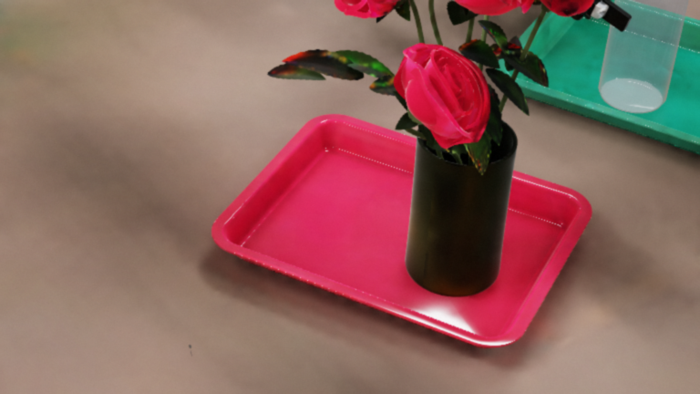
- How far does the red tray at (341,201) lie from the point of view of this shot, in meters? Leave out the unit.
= 1.5
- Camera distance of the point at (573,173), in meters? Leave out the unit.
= 1.5
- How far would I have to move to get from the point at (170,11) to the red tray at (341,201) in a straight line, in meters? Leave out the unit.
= 0.4
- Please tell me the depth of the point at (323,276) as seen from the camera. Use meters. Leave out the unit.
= 1.3
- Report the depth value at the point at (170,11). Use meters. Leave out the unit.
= 1.7
